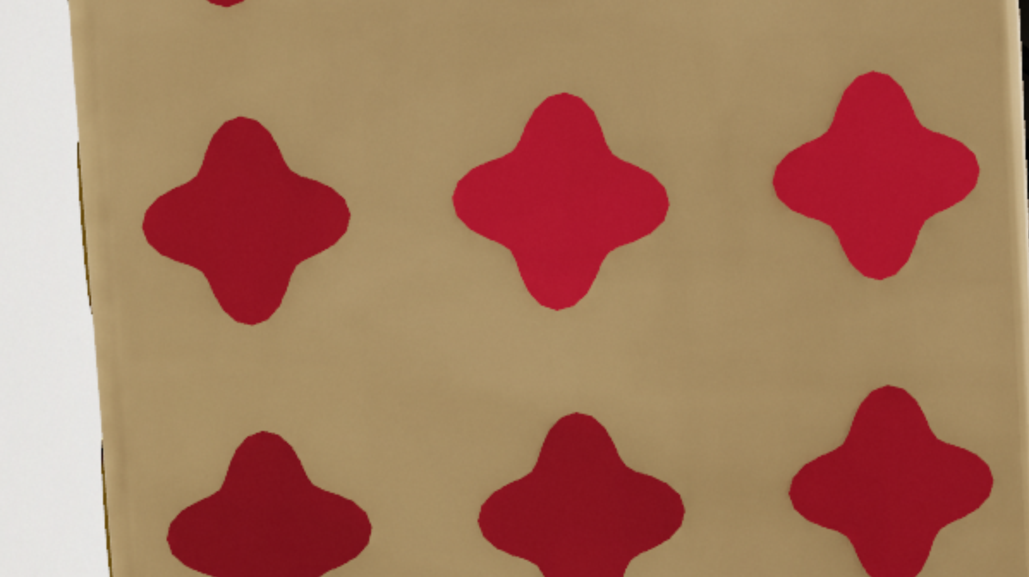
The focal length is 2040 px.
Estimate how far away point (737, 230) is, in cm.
12.0
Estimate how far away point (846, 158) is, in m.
0.12
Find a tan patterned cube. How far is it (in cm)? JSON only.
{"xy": [698, 339], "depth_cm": 12.0}
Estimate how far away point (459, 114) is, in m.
0.12
